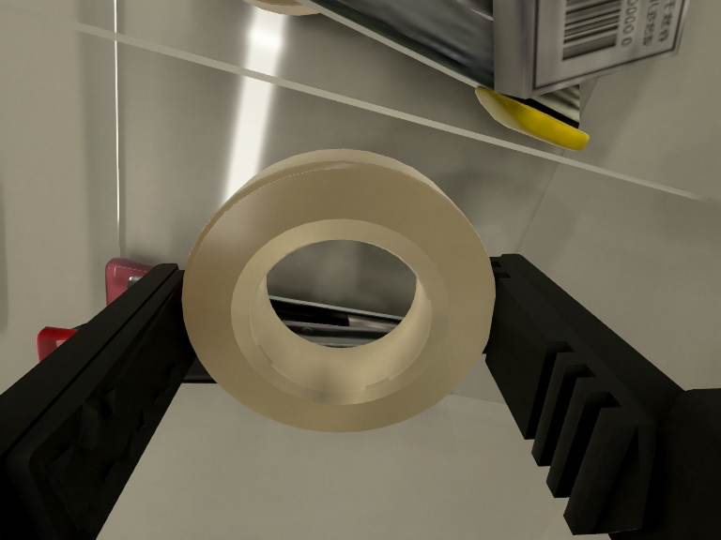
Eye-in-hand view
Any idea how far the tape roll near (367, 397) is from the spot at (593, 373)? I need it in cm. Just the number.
3.8
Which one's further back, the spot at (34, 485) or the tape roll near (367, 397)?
tape roll near (367, 397)
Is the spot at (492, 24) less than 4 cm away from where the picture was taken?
No
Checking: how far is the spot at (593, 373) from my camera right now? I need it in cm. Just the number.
3.9
